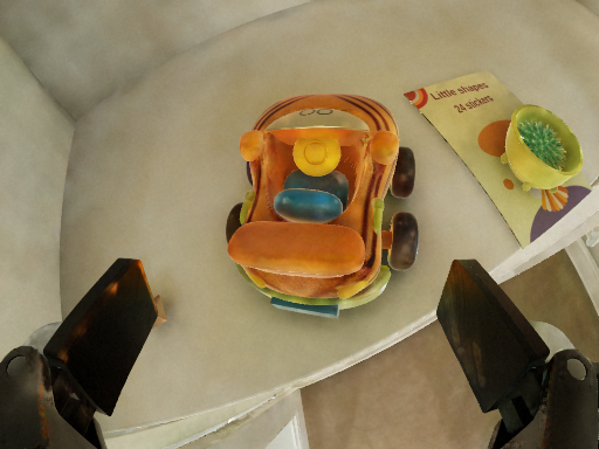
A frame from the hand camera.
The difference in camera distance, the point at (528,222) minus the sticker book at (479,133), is -3 centimetres.
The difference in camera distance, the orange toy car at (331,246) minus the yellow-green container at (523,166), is -4 centimetres.
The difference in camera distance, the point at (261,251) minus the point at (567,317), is -53 centimetres.
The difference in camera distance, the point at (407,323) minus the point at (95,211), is -7 centimetres.
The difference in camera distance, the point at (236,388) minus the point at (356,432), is -52 centimetres.
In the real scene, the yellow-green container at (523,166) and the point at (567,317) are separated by 98 centimetres, point to point.
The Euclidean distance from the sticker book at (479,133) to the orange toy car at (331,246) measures 16 centimetres.
